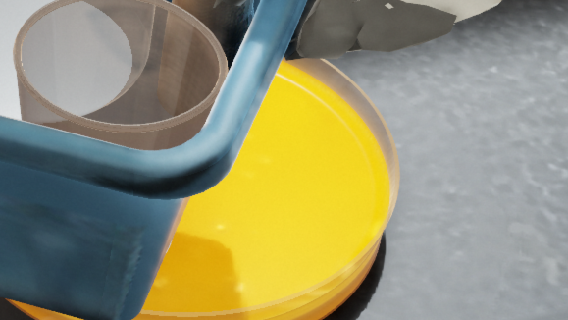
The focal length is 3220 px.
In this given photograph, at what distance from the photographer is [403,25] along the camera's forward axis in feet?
2.191

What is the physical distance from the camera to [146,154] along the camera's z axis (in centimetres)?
65.0

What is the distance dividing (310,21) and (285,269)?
122 millimetres

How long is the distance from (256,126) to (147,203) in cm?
15.5

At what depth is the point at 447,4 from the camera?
2.193 feet

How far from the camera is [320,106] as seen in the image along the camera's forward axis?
32.49 inches

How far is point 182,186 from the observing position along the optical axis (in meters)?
0.649

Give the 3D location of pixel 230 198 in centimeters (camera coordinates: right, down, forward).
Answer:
(-1.3, 1.0, 79.6)

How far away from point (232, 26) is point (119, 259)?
0.255 feet

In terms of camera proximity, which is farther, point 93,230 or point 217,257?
point 217,257

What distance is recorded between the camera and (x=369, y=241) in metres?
0.788

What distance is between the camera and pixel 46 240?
68.4 centimetres

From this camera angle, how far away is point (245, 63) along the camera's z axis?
2.202 ft

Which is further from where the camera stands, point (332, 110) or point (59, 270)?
point (332, 110)

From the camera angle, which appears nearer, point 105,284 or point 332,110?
point 105,284

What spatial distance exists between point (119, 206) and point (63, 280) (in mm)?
34

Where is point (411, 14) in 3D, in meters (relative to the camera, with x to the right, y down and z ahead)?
(0.026, -0.030, 0.667)

